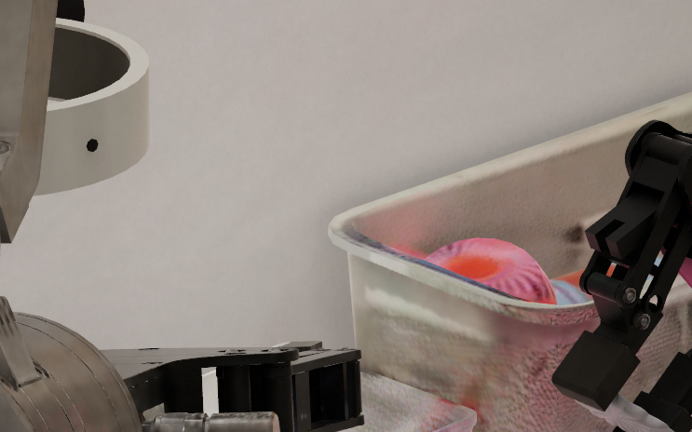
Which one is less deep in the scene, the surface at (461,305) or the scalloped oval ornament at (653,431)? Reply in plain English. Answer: Comparing the surface at (461,305) and the scalloped oval ornament at (653,431), the smaller distance from the camera belongs to the scalloped oval ornament at (653,431).
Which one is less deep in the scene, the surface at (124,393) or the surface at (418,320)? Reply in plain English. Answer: Comparing the surface at (124,393) and the surface at (418,320), the smaller distance from the camera belongs to the surface at (124,393).
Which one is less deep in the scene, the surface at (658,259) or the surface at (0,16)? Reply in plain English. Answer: Comparing the surface at (658,259) and the surface at (0,16), the smaller distance from the camera belongs to the surface at (0,16).
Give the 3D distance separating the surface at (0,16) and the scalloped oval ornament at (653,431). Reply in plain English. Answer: Going straight from the surface at (0,16) to the scalloped oval ornament at (653,431) covers 0.36 meters.
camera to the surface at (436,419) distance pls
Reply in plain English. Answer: Seen from the camera, the surface at (436,419) lies at a depth of 1.23 meters.
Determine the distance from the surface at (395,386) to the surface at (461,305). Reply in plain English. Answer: The real-world distance between the surface at (395,386) and the surface at (461,305) is approximately 0.04 meters.
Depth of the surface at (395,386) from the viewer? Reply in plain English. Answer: The surface at (395,386) has a depth from the camera of 1.24 meters.
